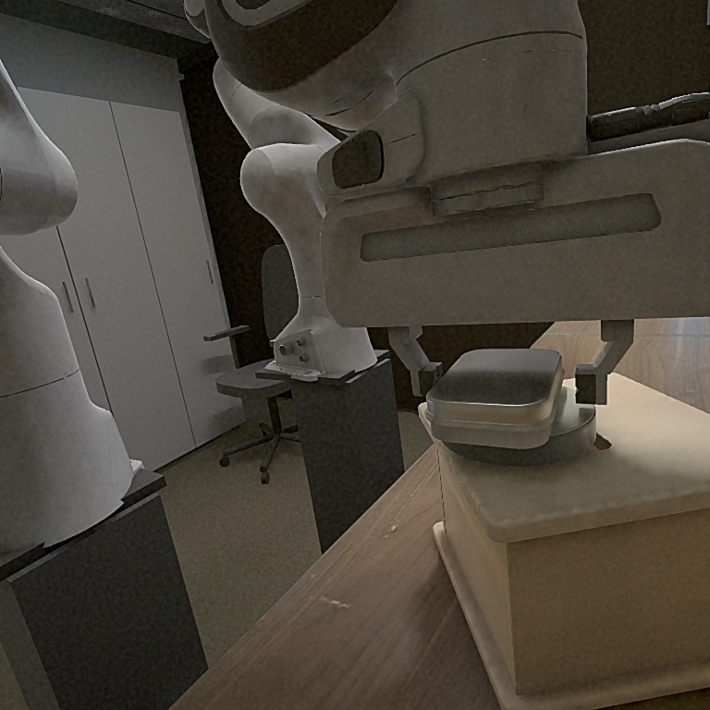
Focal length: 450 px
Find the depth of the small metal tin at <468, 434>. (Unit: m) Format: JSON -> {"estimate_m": 0.22}
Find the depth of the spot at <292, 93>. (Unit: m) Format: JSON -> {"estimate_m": 0.23}
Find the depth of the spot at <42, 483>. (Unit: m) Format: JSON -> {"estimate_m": 0.41}
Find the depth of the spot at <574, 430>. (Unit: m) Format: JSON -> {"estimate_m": 0.23}
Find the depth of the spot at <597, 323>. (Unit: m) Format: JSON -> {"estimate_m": 0.91}
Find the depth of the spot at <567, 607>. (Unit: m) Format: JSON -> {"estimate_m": 0.21}
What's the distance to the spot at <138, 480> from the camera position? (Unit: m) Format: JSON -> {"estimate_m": 0.50}
